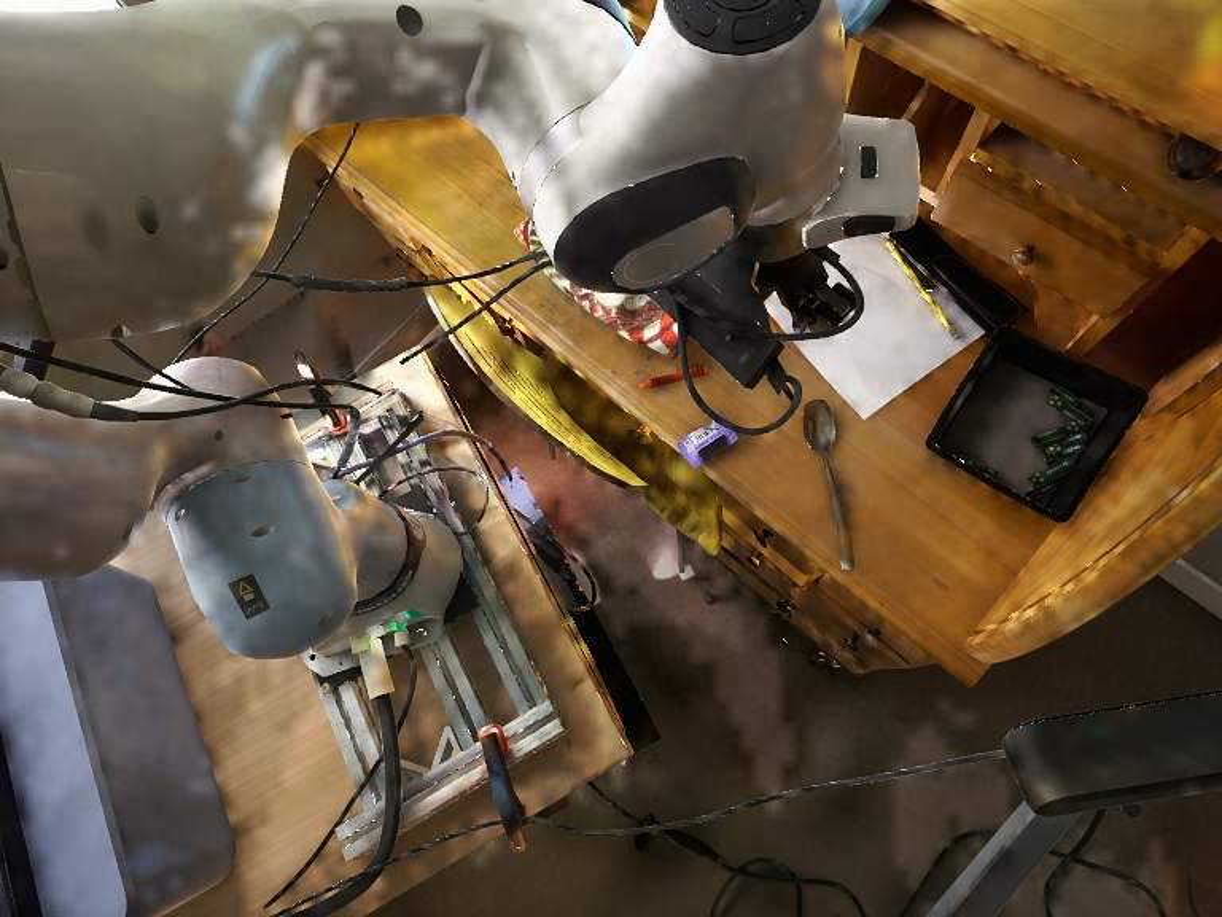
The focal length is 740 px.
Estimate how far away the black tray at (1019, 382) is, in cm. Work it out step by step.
Physical span ≈ 17.2 cm
Edges: (995, 490), (1074, 358)
Span in the image = √((1074 - 995)² + (490 - 358)²) = 154 px
Distance from the camera = focal length × physical span / span in the image = 740 × 17.2 / 154 = 82.6 cm
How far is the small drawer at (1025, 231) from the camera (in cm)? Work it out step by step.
Physical span ≈ 20.5 cm
Edges: (945, 187), (1134, 292)
Span in the image = √((1134 - 945)² + (292 - 187)²) = 216 px
Distance from the camera = focal length × physical span / span in the image = 740 × 20.5 / 216 = 70.2 cm
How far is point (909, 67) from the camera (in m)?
0.645
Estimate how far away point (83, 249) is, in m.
0.241
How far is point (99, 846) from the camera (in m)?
0.663
